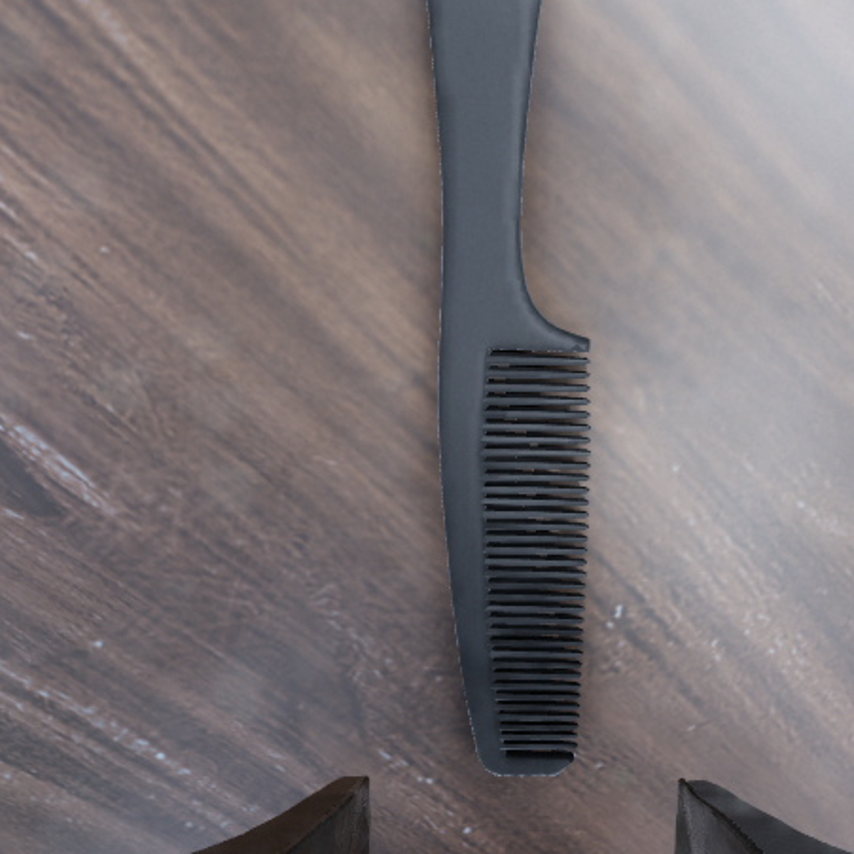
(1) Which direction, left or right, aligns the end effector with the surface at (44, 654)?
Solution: left
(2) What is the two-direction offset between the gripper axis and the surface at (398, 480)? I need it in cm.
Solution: 2.5 cm to the left, 5.3 cm up
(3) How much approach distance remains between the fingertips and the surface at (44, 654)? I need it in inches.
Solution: 1.6 in
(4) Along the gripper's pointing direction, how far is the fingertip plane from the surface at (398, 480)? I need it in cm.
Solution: 2.6 cm
